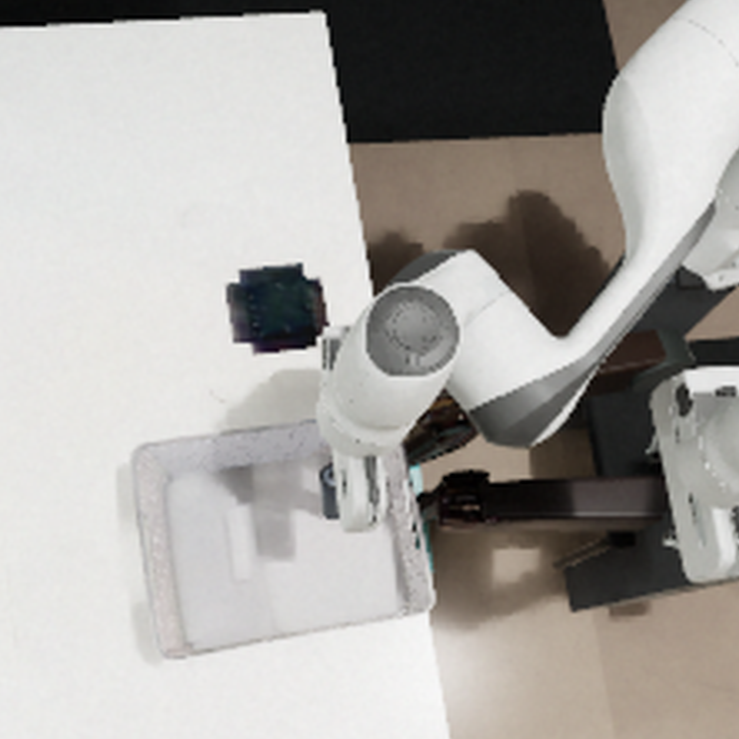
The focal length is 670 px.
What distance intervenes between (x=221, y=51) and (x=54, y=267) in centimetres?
47.6

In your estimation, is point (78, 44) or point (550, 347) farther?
point (78, 44)

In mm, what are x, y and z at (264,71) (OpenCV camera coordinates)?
(-169, -474, 1304)

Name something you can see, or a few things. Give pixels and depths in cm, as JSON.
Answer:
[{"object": "grey container", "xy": [211, 500], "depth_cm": 97.8}]

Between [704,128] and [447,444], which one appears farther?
[447,444]

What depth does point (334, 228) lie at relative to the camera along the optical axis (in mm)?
1185

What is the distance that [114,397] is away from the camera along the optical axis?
3.425ft

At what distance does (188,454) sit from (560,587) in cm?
115.3

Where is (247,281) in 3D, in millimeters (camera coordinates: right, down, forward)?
(-186, -122, 1136)

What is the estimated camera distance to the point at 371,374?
0.509m

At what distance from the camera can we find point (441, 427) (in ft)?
4.270

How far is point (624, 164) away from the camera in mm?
575

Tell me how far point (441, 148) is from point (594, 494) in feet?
4.427

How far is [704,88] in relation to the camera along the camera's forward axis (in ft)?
1.775

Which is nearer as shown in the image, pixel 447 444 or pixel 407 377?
pixel 407 377

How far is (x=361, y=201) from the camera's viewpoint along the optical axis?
2.139m

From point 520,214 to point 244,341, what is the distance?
4.274 feet

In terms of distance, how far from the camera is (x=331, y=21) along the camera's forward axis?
2391 millimetres
